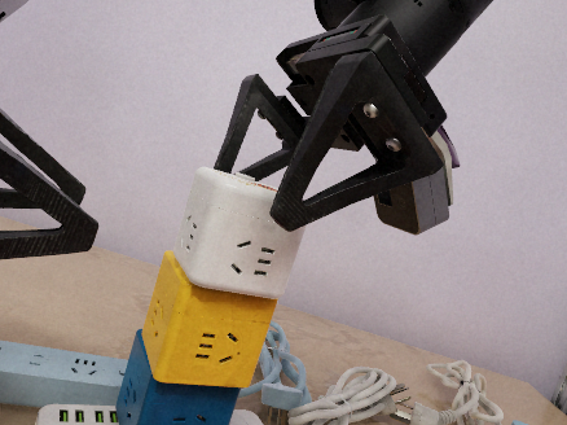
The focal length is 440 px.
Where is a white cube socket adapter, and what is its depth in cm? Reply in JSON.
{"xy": [260, 250], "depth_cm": 22.9}
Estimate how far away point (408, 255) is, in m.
0.756
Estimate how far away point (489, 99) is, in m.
0.713
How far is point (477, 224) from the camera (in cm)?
74.1
